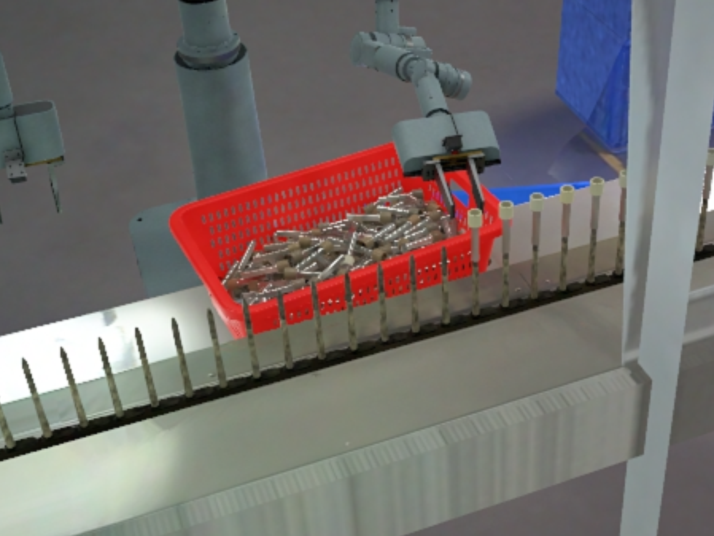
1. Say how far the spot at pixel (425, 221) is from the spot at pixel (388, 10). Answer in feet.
1.5 ft
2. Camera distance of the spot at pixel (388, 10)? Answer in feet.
7.2 ft
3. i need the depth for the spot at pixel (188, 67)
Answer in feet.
8.1 ft
